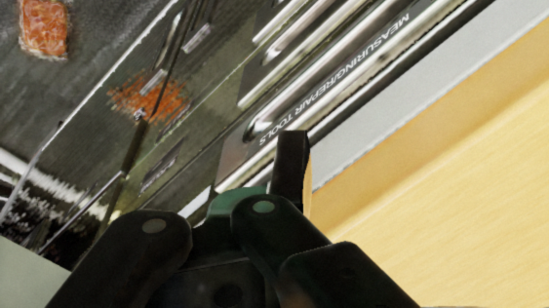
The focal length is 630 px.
Left or right: where is the spot at pixel (200, 183) relative to the jaws? Reply in plain English. The side of the gripper that the spot at pixel (200, 183) is on is the left.
Please report the left/right offset of the spot at pixel (482, 158) from the gripper. Reply in plain English. The left/right displacement of the spot at pixel (482, 158) relative to the tool tip is 1.3 inches to the right.
Determine the axial distance between the fingertips and the spot at pixel (482, 158). Reply in plain English. The along-axis distance from the fingertips to the spot at pixel (482, 158) works out to 2.7 inches.
To get the spot at pixel (200, 183) straight ahead of the gripper, up or down in its camera view? Reply in plain English. To aim directly at the spot at pixel (200, 183), the end effector must shift, in its own camera frame, down.
